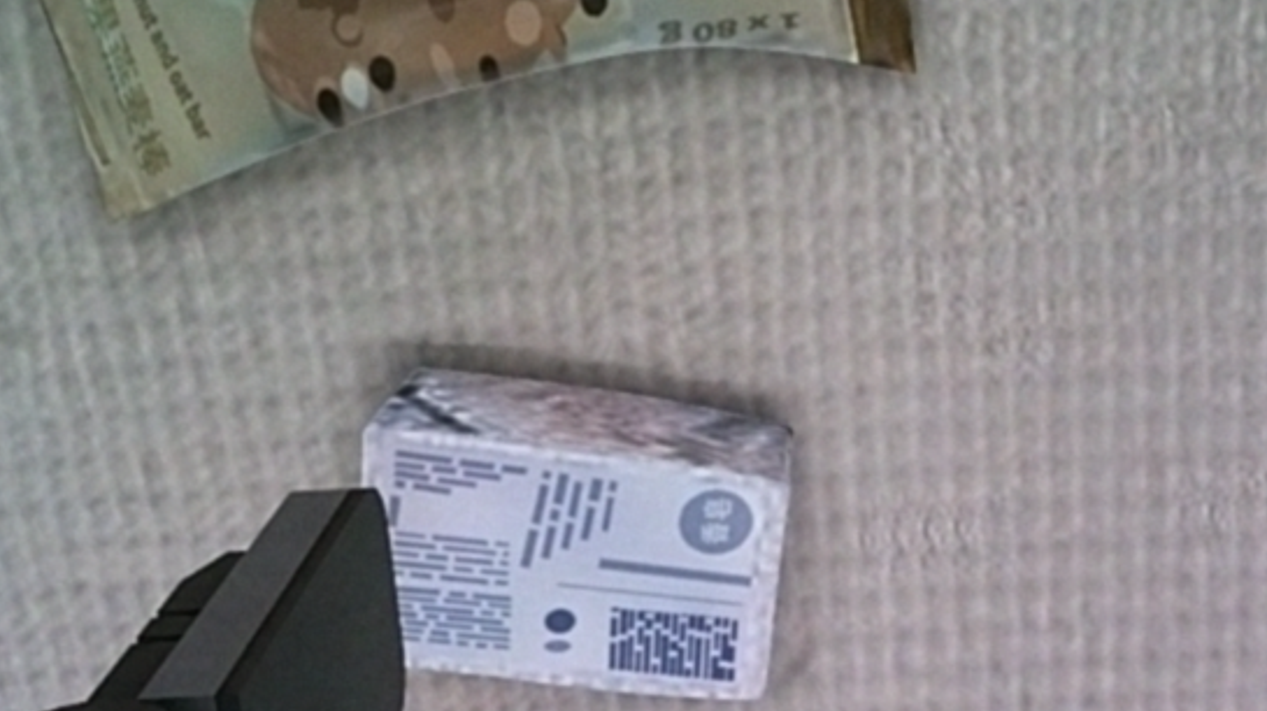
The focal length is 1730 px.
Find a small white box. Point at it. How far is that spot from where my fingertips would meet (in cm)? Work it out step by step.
Where the fingertips would meet: pixel (885, 533), depth ≈ 15.5 cm
Small white box: pixel (459, 465), depth ≈ 38.6 cm
Ahead = object depth - fingertip depth = 38.6 - 15.5 = 23.1 cm
Right of the fingertips ≈ -8.6 cm
Down from the fingertips ≈ 2.6 cm
Straight-line distance = sqrt(ahead^2 + right^2 + down^2) = sqrt(23.1^2 + (-8.6)^2 + 2.6^2) = 24.8 cm
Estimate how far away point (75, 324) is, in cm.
41.0
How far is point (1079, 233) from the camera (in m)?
0.410
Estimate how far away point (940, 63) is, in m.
0.396
